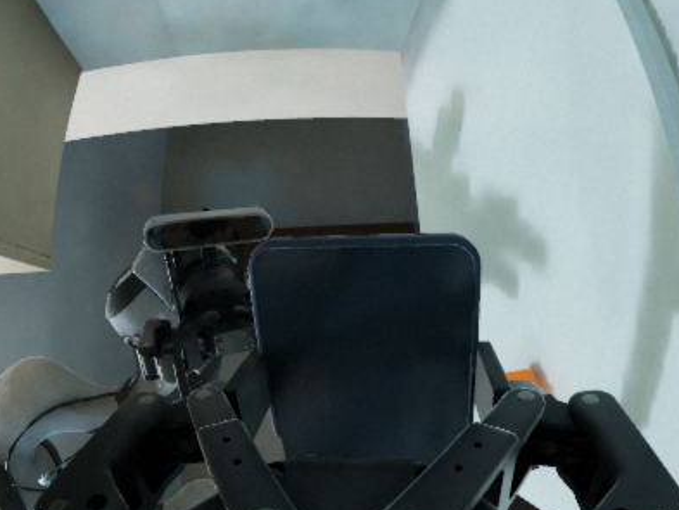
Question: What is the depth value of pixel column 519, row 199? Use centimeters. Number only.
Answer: 27.1

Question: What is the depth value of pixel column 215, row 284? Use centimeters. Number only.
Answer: 35.1

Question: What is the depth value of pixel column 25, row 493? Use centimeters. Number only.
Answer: 39.6

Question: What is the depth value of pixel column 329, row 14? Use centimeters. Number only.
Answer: 49.6

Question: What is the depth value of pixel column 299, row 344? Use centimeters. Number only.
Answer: 14.4

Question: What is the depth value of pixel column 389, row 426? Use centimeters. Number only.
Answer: 14.7

